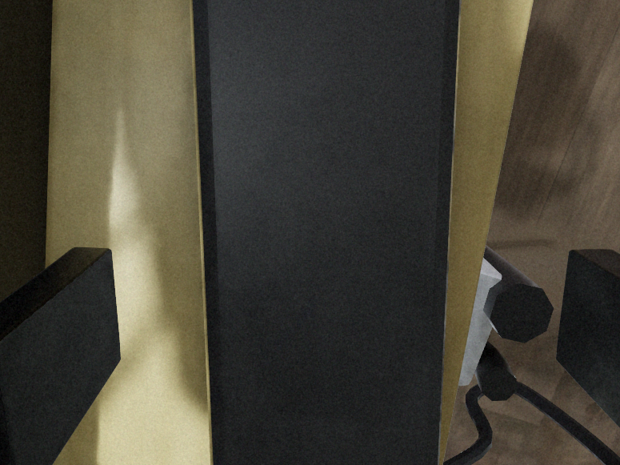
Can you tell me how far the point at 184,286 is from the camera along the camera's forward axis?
0.17 metres

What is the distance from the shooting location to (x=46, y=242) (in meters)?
0.17

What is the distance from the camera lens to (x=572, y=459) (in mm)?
1030

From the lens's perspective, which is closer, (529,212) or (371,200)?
(371,200)

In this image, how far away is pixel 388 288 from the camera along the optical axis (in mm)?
138

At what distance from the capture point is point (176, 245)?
16.9cm

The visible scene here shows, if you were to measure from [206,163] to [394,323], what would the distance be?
6.3 cm

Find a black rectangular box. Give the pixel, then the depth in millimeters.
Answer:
(300, 186), 131 millimeters

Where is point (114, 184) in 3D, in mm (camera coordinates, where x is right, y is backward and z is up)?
(-60, -164, 15)

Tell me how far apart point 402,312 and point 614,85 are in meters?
0.91

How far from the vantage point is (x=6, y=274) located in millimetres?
143

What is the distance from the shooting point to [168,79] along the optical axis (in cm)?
15.6

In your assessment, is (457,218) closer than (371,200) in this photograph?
No

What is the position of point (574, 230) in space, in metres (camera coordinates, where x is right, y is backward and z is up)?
(0.455, -0.928, 0.004)

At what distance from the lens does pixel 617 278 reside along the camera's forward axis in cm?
7.9

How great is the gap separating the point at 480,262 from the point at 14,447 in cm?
14.2

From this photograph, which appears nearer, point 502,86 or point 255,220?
point 255,220

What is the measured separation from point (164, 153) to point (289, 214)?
5.3 centimetres
